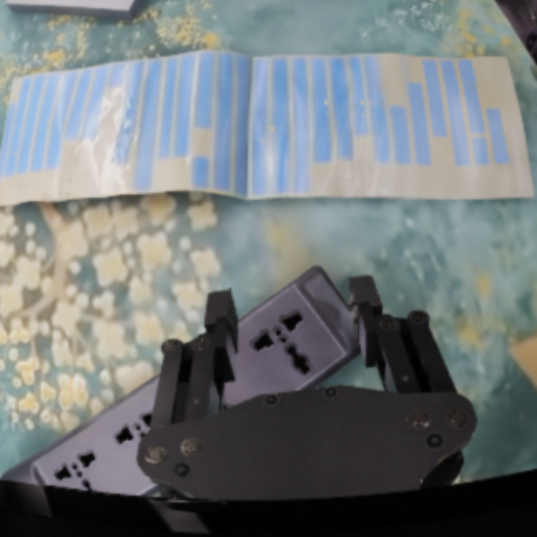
Operator: remaining fingertip advance to the blue striped paper sheet located at (316, 132) in inches? Return JSON.
Robot: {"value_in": 5.8}
Operator: Is the blue striped paper sheet located at (316, 132) on the gripper's line, within 0.5 inches? Return JSON.
Robot: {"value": false}
Operator: How far away from the fingertips is the spot at pixel (157, 278) in inches? Return JSON.
Robot: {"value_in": 5.1}
Operator: Calculate the tool-frame translation, excluding approach, that aligns the gripper with the spot at pixel (19, 349). Answer in inches. Return JSON. Positive means right and down.
Robot: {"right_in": -6.5, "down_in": 3.9}
Operator: How far is the spot at pixel (140, 172) laterally from where the fingertips are in inches? Return JSON. Positive means right.
Robot: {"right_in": -3.2}
Operator: How far is it, along the gripper's heading, from the fingertips to the spot at pixel (140, 172) in inches? Return JSON.
Robot: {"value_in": 5.0}
Operator: Tell me the along-axis distance from the gripper's tips to the spot at pixel (19, 349). Answer in inches. Return JSON.
Robot: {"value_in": 2.3}
